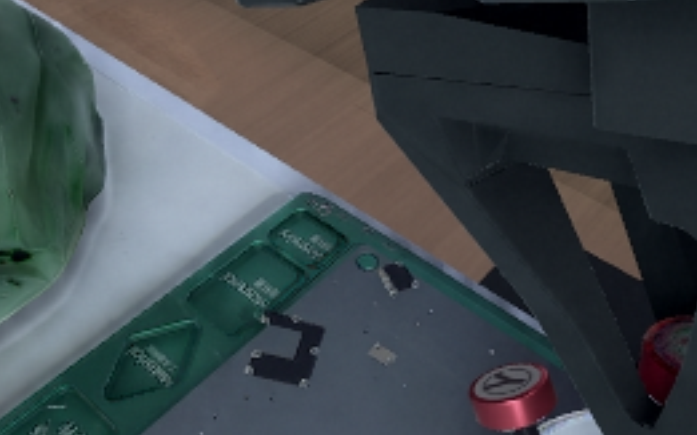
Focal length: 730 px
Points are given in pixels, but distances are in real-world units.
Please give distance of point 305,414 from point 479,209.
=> 18.6 cm
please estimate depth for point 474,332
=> 30.6 cm
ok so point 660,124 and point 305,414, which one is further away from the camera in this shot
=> Point 305,414
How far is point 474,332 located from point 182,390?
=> 12.2 cm
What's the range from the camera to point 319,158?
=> 155.1 cm
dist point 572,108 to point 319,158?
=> 147.9 cm
